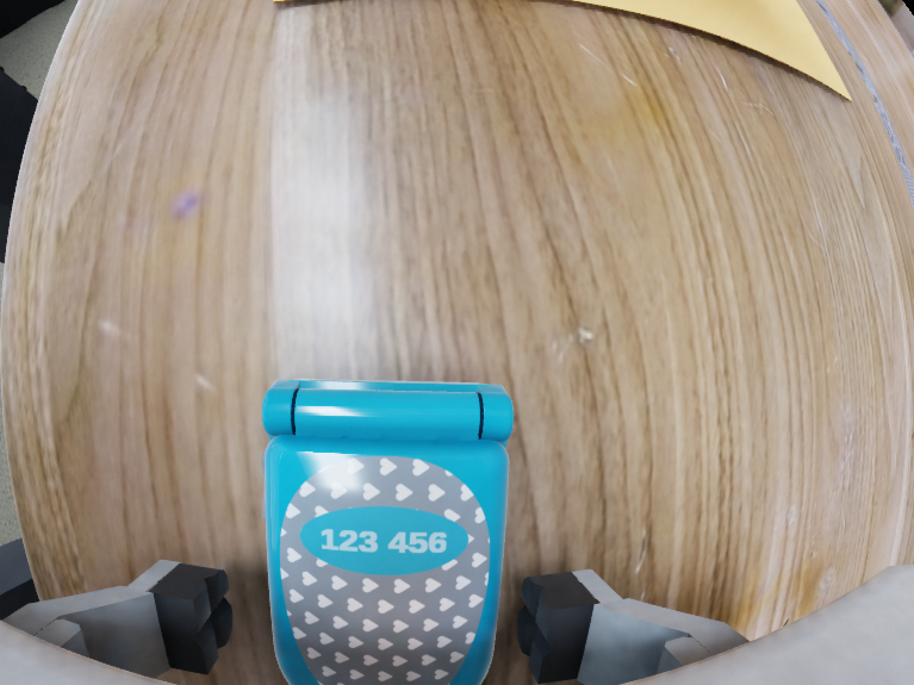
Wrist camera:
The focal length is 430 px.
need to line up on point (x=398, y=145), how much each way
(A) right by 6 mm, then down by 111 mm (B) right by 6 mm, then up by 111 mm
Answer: B
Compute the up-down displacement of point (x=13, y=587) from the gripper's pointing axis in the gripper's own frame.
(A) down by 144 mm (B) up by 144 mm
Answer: A
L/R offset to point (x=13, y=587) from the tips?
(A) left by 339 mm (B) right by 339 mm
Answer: A
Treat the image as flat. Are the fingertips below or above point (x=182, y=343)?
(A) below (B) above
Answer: A
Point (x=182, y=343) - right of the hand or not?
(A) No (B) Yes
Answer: A
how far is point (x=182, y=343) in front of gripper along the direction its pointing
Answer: 24 mm
